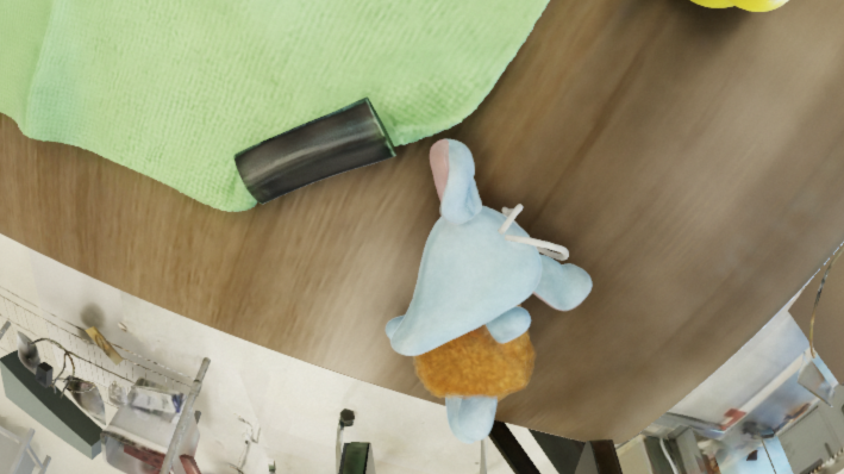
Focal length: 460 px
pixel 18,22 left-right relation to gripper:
left
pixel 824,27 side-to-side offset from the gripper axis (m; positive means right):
+0.125
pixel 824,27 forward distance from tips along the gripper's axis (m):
0.050
